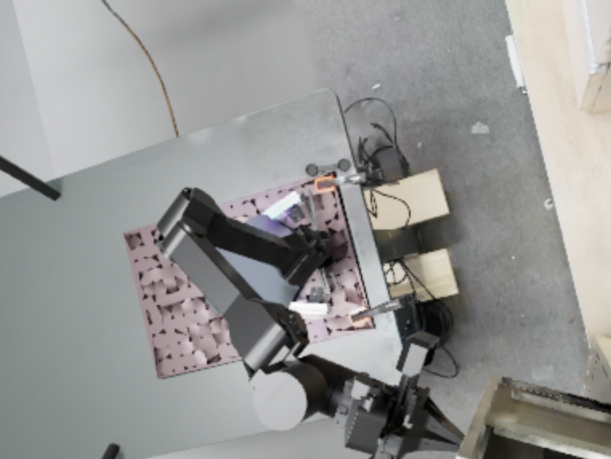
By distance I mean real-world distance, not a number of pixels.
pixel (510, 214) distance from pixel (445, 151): 0.3 m.
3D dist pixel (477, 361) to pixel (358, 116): 0.9 m.
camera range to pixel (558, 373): 1.9 m.
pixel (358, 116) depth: 2.2 m.
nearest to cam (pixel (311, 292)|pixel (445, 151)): Pixel (311, 292).
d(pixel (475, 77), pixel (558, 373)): 0.9 m.
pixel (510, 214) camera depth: 2.0 m.
